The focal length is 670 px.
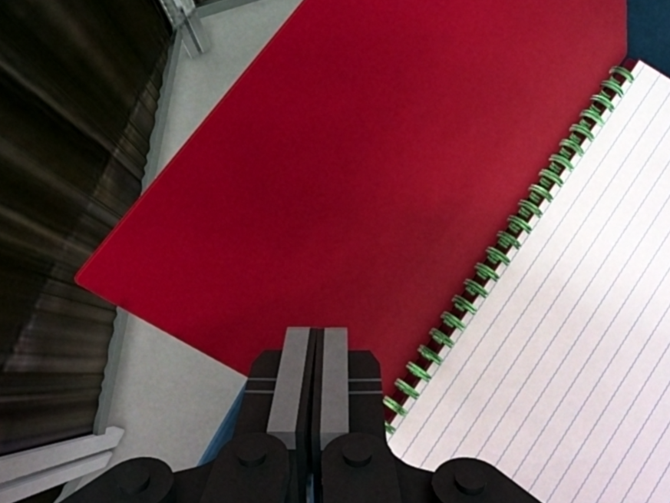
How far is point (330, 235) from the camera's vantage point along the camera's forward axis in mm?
192

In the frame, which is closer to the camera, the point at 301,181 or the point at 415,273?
the point at 301,181

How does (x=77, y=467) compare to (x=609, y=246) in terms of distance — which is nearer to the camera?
(x=609, y=246)

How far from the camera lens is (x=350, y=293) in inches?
8.47

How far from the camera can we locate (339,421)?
12.2 cm

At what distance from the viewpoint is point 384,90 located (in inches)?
7.11

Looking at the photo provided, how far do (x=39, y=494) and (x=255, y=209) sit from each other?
78.9 cm

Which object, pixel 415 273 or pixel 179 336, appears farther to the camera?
pixel 415 273

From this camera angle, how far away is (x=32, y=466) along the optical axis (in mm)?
726

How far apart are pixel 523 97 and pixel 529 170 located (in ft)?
0.138

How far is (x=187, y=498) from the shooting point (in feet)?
0.365

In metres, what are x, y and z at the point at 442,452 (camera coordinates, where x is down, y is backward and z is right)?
(0.080, -0.266, 0.043)

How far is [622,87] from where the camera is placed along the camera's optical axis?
0.960ft

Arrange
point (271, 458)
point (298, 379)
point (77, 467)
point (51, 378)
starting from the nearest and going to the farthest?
point (271, 458)
point (298, 379)
point (51, 378)
point (77, 467)

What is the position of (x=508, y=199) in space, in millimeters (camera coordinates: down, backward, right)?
(-22, -275, 72)

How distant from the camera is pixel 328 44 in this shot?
0.157 m

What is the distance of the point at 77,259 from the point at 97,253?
69.1cm

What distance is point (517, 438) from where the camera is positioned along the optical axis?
267mm

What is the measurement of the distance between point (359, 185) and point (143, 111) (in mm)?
797

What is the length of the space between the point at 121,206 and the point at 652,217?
0.736 meters

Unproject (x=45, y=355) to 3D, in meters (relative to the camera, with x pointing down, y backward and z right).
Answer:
(0.112, -0.728, -0.309)

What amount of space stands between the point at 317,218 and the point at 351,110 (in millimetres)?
31

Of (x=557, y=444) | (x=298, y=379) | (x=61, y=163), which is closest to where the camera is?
(x=298, y=379)
